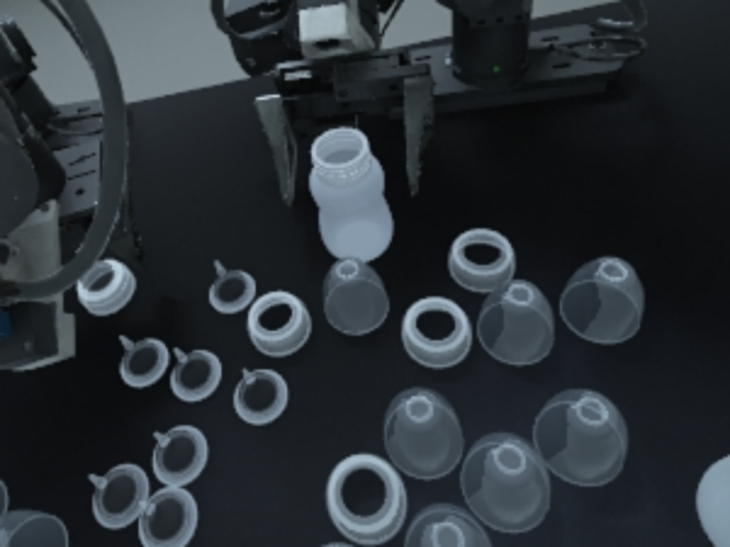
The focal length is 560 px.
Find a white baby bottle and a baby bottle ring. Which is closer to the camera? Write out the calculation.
White baby bottle: at (337, 154), depth ≈ 39.9 cm
Baby bottle ring: at (380, 533), depth ≈ 29.3 cm
Depths: 29.3 < 39.9
Closer to the camera: baby bottle ring
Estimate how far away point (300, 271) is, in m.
0.43
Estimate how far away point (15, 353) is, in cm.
28.7
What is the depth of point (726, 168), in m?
0.40
